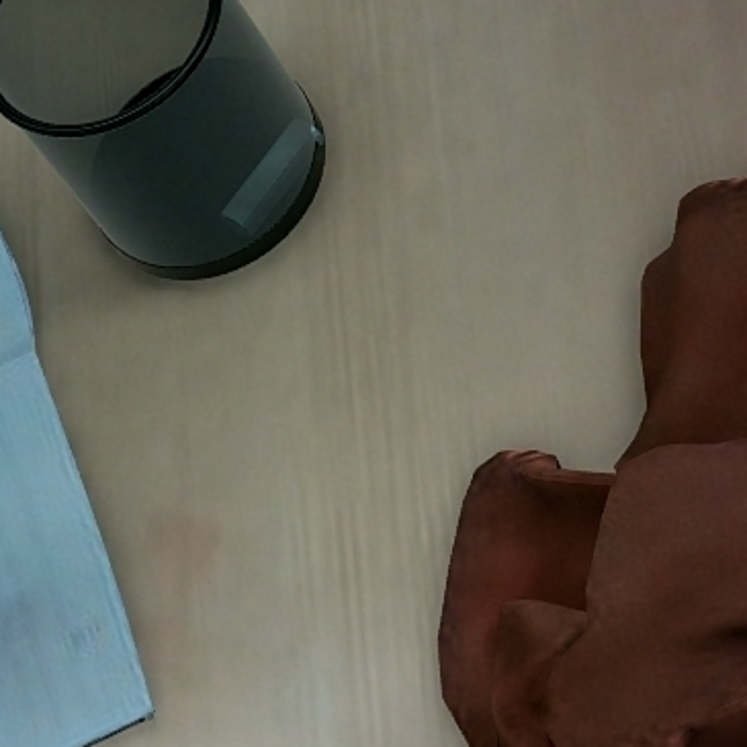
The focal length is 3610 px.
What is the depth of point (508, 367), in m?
1.15
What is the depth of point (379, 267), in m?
1.19
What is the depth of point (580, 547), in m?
1.09
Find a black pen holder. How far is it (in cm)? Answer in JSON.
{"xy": [164, 101], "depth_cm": 113.3}
